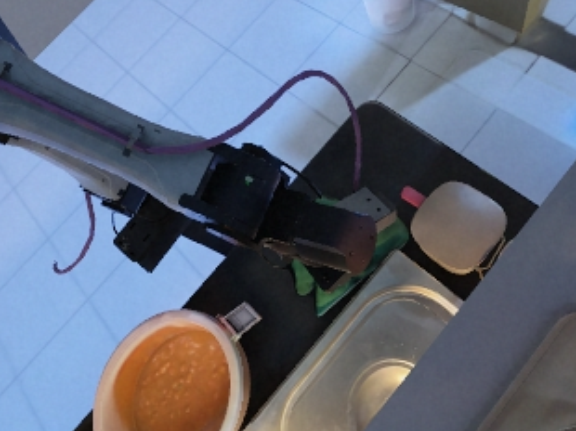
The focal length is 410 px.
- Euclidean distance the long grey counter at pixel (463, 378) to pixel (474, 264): 37.0 cm
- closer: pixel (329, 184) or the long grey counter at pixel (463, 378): the long grey counter at pixel (463, 378)
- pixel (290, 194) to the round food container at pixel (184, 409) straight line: 40.3 cm
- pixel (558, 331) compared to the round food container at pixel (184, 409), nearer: pixel (558, 331)
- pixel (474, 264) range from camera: 48.9 cm
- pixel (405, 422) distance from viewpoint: 16.2 cm
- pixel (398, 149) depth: 64.5 cm
